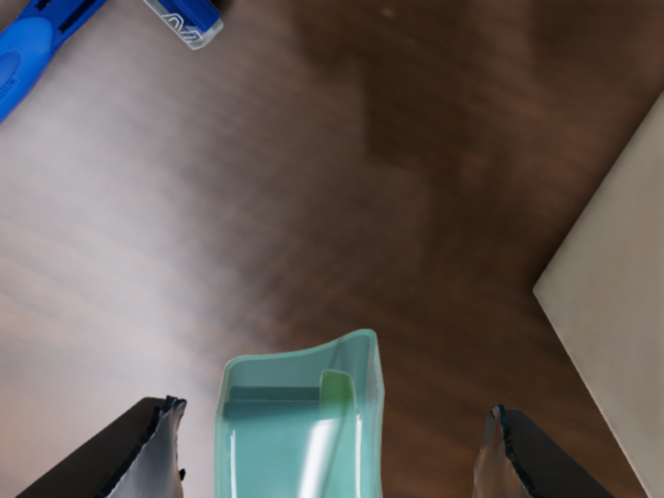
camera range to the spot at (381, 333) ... 17.7 cm.
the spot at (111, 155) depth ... 15.7 cm.
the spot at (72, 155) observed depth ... 15.7 cm.
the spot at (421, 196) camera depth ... 16.1 cm.
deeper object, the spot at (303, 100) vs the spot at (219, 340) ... The spot at (219, 340).
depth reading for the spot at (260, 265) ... 16.9 cm.
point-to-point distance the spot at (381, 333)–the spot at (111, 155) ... 7.6 cm.
